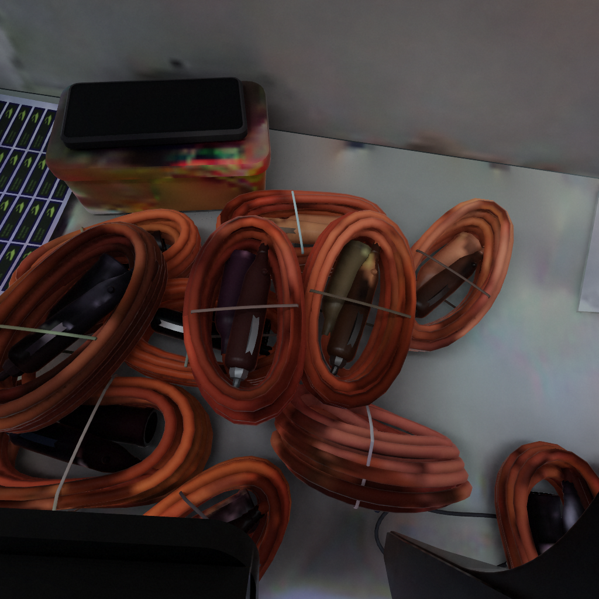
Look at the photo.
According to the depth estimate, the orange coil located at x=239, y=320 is 25.0 centimetres from the camera.
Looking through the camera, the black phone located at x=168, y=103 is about 33.5 centimetres away.
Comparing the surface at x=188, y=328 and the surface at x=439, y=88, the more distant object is the surface at x=439, y=88.
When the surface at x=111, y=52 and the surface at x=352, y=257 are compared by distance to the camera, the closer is the surface at x=352, y=257.
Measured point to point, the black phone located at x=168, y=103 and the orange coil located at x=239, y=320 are 21.1 centimetres apart.
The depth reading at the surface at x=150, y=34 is 36.4 centimetres.
